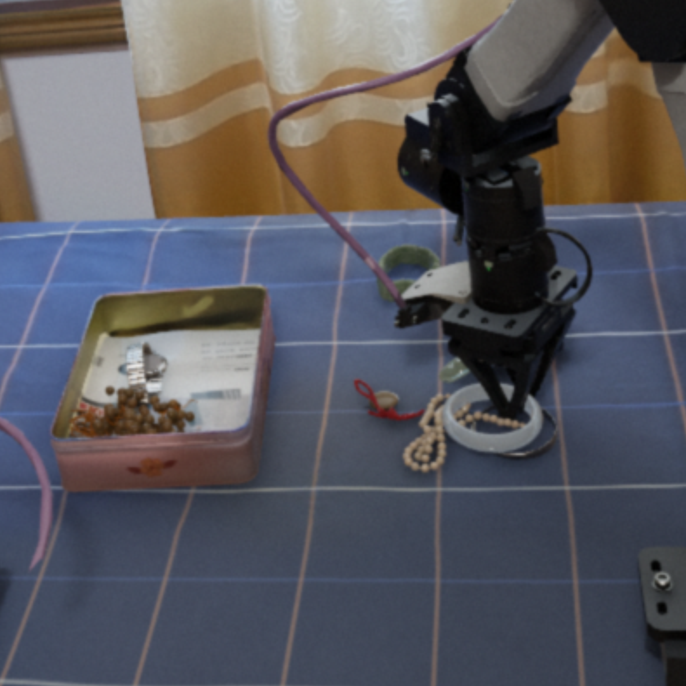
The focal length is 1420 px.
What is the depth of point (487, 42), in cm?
93.0
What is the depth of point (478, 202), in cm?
100.1
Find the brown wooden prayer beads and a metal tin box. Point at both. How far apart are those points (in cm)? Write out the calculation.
Brown wooden prayer beads: pixel (127, 402), depth ≈ 112.4 cm
Metal tin box: pixel (146, 462), depth ≈ 106.0 cm
Offset in the image plane ≈ 4.0 cm
Depth offset = 112.4 - 106.0 = 6.4 cm
Straight-line distance = √(offset in the image plane² + depth offset²) = √(4.0² + 6.4²) = 7.5 cm
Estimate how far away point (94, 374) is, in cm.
119.6
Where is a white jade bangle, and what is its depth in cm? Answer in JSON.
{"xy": [469, 396], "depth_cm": 110.2}
